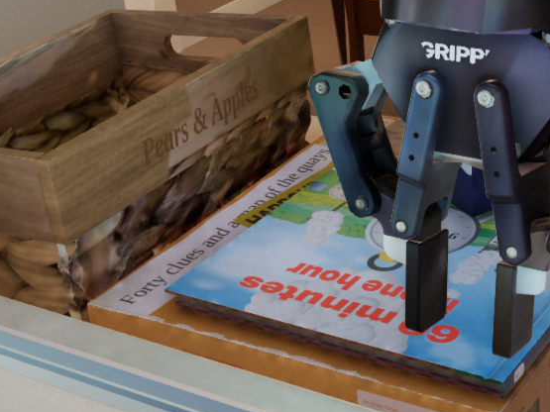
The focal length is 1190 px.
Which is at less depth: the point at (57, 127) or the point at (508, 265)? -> The point at (508, 265)
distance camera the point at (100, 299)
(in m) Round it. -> Around 0.67 metres
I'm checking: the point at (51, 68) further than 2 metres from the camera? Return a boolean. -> False
